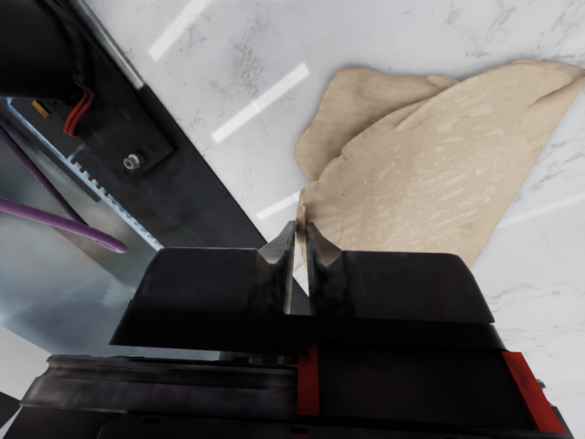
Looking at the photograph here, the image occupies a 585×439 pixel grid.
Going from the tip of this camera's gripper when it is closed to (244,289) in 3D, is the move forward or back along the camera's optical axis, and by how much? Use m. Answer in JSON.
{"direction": "back", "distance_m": 0.112}

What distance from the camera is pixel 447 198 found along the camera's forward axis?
0.16m

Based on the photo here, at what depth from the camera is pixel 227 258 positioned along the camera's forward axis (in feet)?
0.12

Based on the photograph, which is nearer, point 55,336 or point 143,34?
point 143,34

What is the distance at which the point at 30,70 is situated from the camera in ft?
0.38

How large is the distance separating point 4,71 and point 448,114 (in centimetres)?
27.7

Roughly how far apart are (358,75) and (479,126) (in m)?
0.10

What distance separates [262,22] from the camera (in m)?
0.13

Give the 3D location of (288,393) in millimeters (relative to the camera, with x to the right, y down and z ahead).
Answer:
(-1, 26, 29)

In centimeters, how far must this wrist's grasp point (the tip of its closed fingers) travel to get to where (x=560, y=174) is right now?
21.6

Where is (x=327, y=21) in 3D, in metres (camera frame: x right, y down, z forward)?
(0.024, -0.133, 0.127)

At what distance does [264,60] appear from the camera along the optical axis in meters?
0.14

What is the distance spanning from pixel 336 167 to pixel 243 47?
0.365 ft

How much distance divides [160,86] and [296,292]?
9.77 inches

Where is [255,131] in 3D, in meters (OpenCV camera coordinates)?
(-0.032, -0.076, 0.163)

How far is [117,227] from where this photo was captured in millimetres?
227

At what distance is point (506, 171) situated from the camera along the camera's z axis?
0.493ft

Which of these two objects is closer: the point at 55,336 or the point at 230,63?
the point at 230,63

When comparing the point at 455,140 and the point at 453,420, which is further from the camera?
the point at 455,140

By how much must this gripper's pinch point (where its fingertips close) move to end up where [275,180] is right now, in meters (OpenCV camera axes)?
(-0.023, -0.037, 0.037)

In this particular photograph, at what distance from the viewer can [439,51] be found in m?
0.13

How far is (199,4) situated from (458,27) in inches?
6.82

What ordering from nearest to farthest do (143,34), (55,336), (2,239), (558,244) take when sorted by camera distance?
(143,34) < (558,244) < (2,239) < (55,336)

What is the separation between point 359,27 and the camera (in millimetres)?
127

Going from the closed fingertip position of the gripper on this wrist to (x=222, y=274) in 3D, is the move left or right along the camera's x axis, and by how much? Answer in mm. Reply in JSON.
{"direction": "left", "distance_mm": 19}

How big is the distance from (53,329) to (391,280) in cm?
59.6

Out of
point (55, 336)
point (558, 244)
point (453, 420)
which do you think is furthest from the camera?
point (55, 336)
